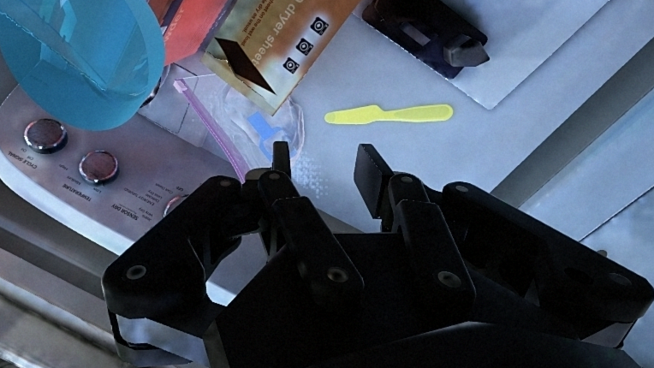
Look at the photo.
For the black holder located at (x=445, y=48) versus the blue bowl located at (x=100, y=30), the deeper object is the black holder.
Along the camera's viewing axis, the surface at (x=197, y=317) is 7.8 centimeters out.
The distance between the lens and the yellow utensil located at (x=346, y=116) is 48.7 centimeters.
From where the picture was taken, the dryer knob located at (x=103, y=171) is about 42.1 centimeters away.
Straight-line distance, the black holder located at (x=445, y=48) to the blue bowl located at (x=100, y=30): 36.4 centimeters.
